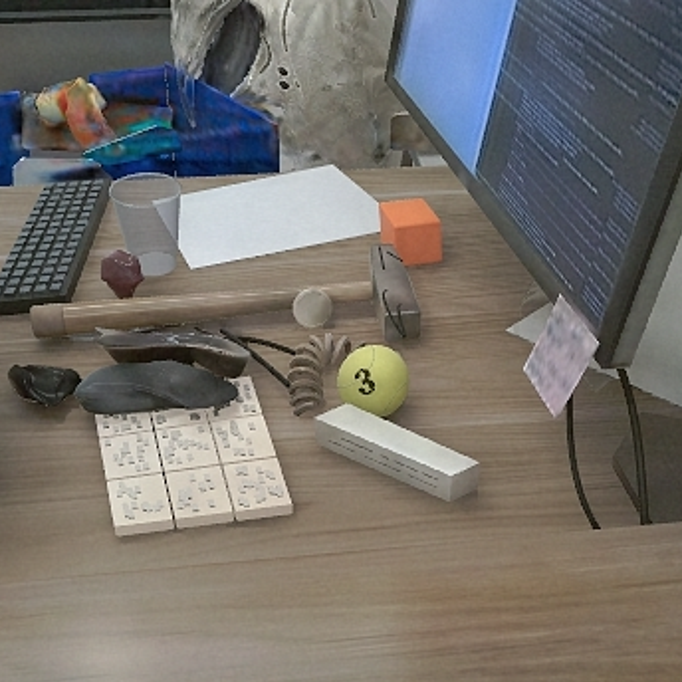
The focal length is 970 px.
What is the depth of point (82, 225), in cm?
118.8
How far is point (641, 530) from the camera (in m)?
0.72
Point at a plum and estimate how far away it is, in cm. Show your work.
Location: (115, 268)
Edge pixels: (109, 285), (138, 260)
Apparent size = sqrt((138 - 109)**2 + (285 - 260)**2) = 38 px
Physical size ~ 4.2 cm
Depth = focal length * physical size / apparent size = 970 * 4.2 / 38 = 107.2 cm
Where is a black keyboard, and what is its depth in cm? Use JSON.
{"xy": [34, 268], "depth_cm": 109.6}
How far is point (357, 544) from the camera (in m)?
0.78
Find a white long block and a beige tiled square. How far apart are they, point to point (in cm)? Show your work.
White long block: pixel (375, 433), depth ~ 84.1 cm
Beige tiled square: pixel (131, 449), depth ~ 85.7 cm
Offset across the image ~ 21.5 cm
Depth offset = 85.7 - 84.1 = 1.6 cm
Straight-line distance = sqrt(offset across the image**2 + depth offset**2) = sqrt(21.5**2 + 1.6**2) = 21.6 cm
